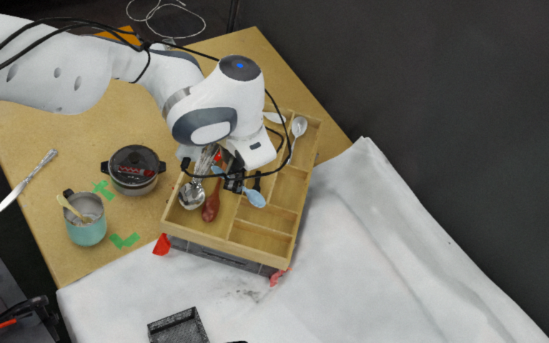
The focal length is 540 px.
From the camera, how far is the black mesh basket at 170,324 in feet? Number only.
4.0

Compute the depth of the pot lid at 138,156 in camera coordinates. Measure in feet. Number only.
4.4

I'm wondering whether the pot lid at 138,156 is less wide than 0.9 ft. (Y/N)
Y

